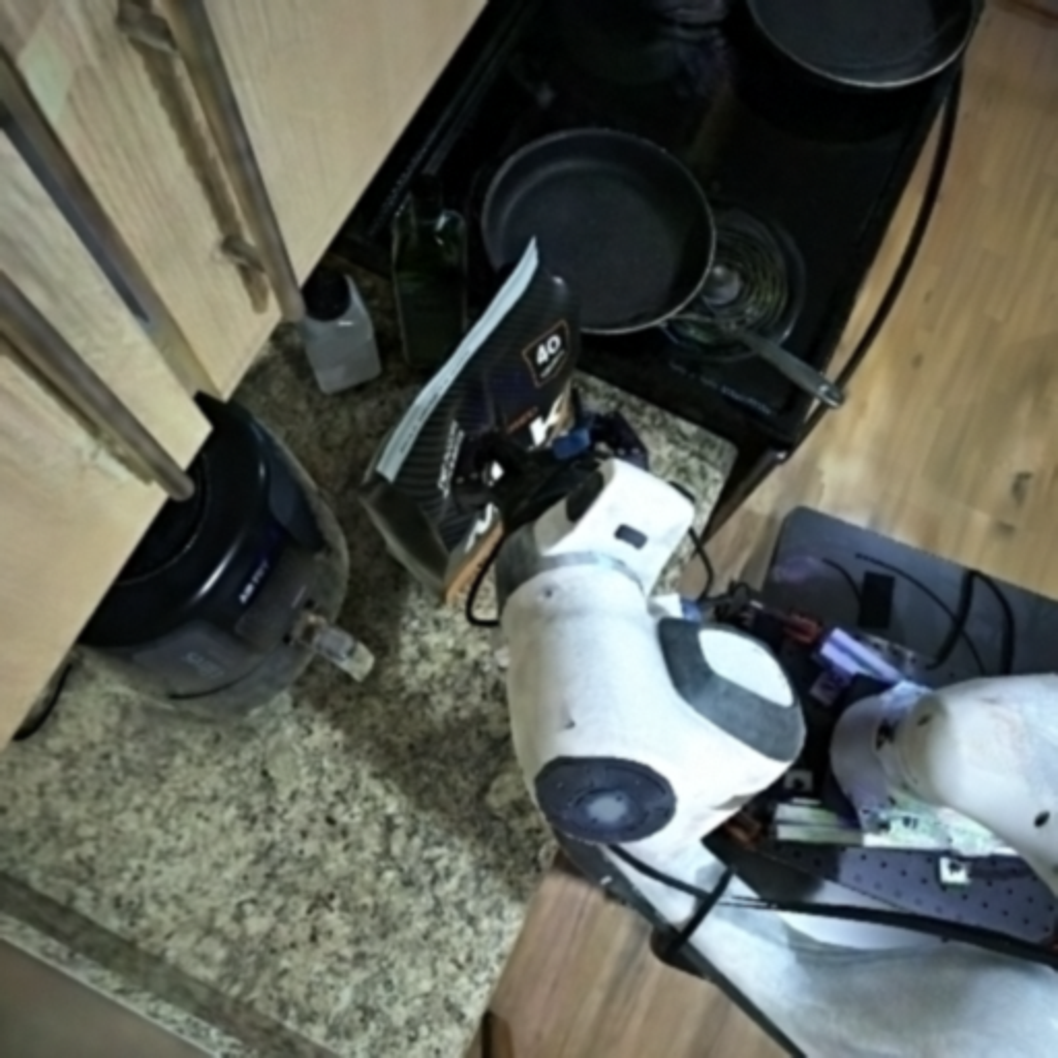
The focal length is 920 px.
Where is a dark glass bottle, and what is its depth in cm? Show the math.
Location: (428, 302)
Edge pixels: (395, 288), (464, 288)
Size in pixels = 464 - 395 = 69 px
Physical size ≈ 7.3 cm
Depth = focal length × physical size / size in pixels = 920 × 7.3 / 69 = 97.3 cm
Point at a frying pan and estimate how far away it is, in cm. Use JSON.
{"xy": [625, 257], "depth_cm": 112.2}
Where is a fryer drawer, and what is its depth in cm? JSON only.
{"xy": [282, 664], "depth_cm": 91.4}
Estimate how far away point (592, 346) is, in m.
1.097
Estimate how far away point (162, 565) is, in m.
0.727
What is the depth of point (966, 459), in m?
2.161
